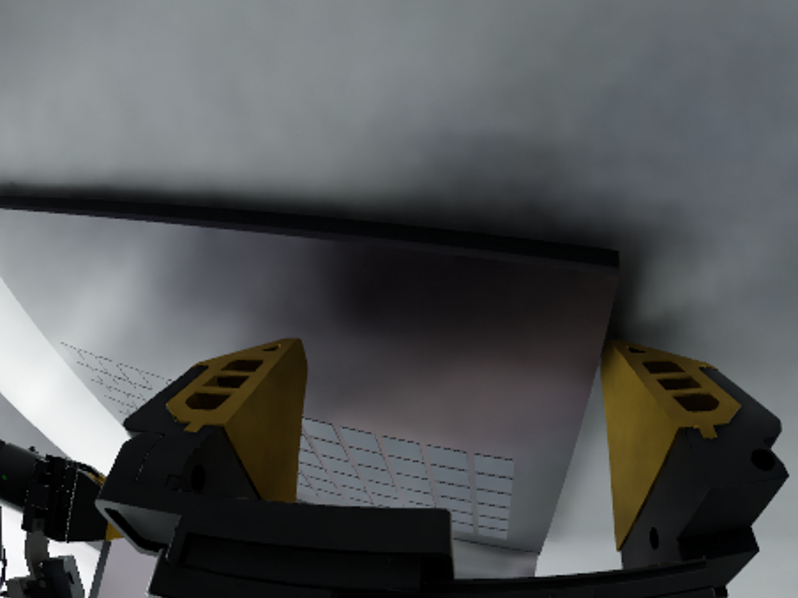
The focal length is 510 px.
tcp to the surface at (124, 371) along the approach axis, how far about 59 mm
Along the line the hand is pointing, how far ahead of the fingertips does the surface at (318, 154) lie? about 9 mm
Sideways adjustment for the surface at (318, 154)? left: 37 mm
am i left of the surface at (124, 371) nope
